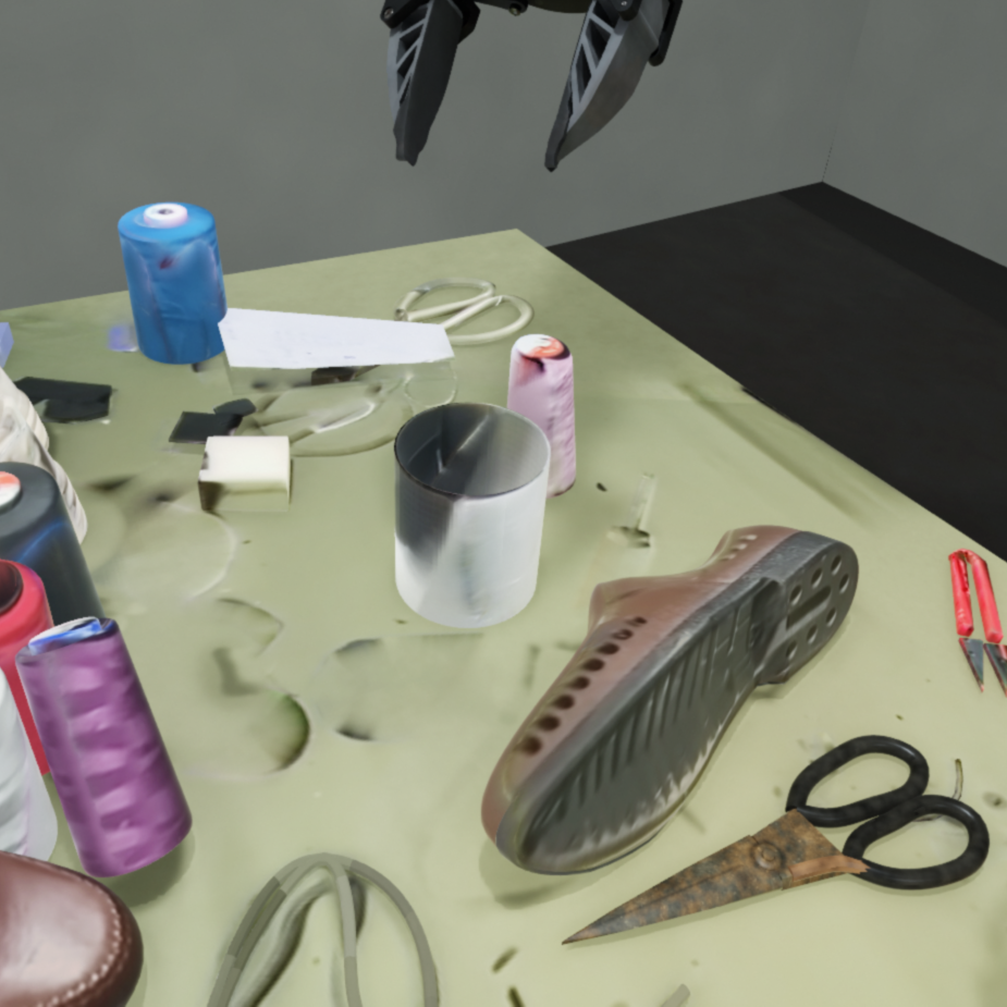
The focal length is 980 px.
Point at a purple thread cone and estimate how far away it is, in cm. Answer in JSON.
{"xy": [102, 716], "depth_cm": 39.7}
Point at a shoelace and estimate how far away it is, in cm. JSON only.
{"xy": [230, 984], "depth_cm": 38.8}
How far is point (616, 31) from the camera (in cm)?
39.7
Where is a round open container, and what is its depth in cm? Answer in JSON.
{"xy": [474, 499], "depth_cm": 49.5}
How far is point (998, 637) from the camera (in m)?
0.560
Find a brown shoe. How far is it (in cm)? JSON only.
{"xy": [710, 619], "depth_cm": 45.5}
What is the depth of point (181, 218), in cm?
70.7
